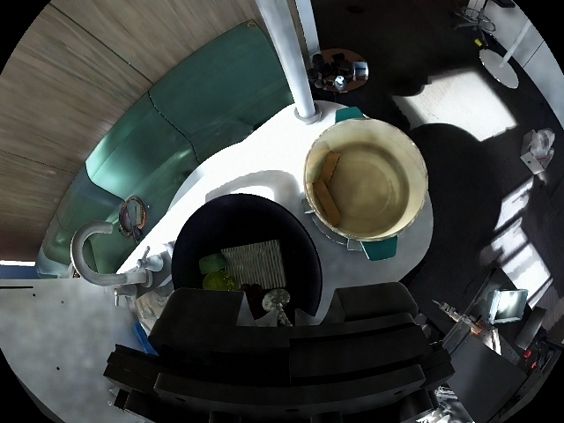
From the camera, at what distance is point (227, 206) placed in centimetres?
23.9

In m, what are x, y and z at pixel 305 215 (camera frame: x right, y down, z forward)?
(0.031, 0.005, 0.286)

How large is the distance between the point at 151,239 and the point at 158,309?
0.467ft

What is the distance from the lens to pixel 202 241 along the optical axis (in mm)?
258

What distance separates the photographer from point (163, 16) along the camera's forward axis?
2.140 ft

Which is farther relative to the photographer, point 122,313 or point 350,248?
point 122,313

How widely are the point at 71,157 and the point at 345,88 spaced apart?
2003 mm

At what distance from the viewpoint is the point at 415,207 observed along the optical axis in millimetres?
186

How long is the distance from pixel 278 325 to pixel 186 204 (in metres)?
0.27

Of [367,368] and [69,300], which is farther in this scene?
[69,300]

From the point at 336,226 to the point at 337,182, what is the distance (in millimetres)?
52

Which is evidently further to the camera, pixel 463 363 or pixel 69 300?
pixel 463 363

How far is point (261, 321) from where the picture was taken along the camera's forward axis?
101mm

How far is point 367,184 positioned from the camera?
0.24 m

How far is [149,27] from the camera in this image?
669 millimetres

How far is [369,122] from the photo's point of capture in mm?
200

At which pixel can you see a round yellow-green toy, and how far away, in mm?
(211,284), 233 mm

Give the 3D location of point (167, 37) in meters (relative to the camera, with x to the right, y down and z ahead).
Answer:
(-0.619, -0.944, 0.784)
